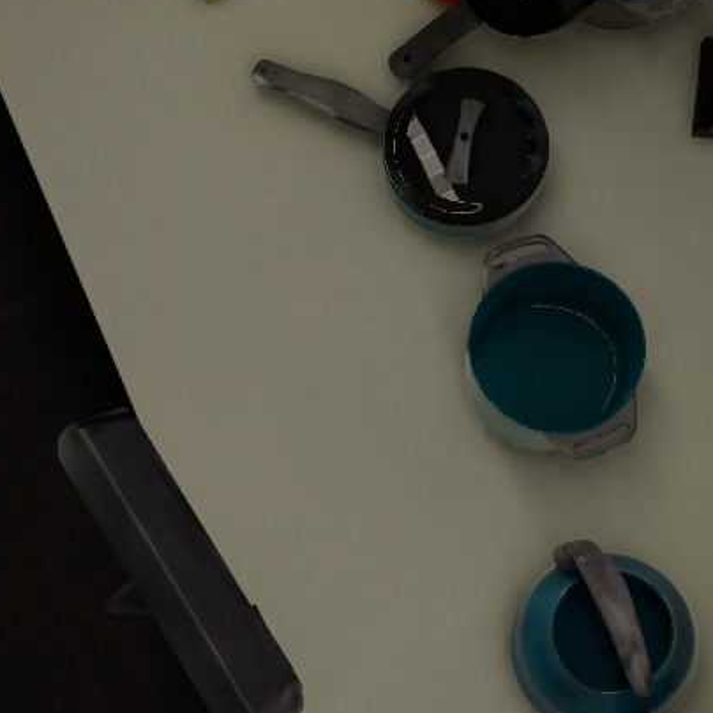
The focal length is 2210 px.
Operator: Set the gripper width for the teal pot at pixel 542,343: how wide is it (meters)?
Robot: 0.12 metres
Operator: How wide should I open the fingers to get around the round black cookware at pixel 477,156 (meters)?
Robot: 0.11 metres
